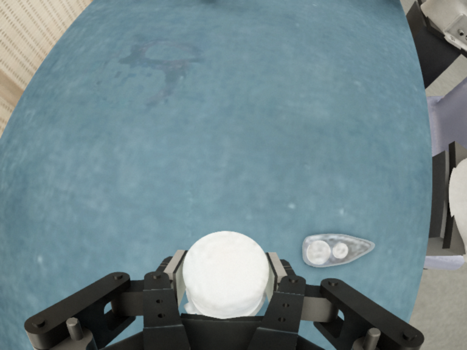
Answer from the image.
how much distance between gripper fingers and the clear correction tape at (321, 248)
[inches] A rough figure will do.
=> 5
